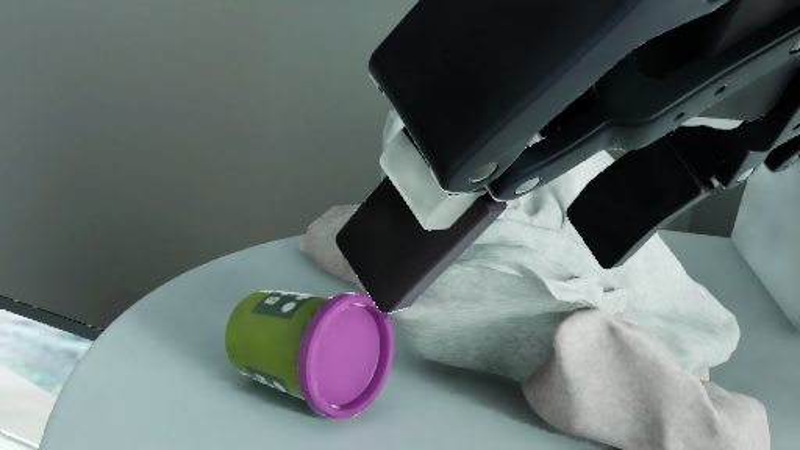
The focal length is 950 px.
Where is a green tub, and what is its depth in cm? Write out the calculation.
Position in the image: (249, 336)
Edge pixels: (260, 381), (284, 292)
Apparent size = √((284 - 260)² + (381 - 292)²) = 92 px
Physical size ≈ 3.8 cm
Depth = focal length × physical size / apparent size = 950 × 3.8 / 92 = 39.2 cm
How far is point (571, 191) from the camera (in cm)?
41.3
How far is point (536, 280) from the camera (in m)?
0.327
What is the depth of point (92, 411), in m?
0.356
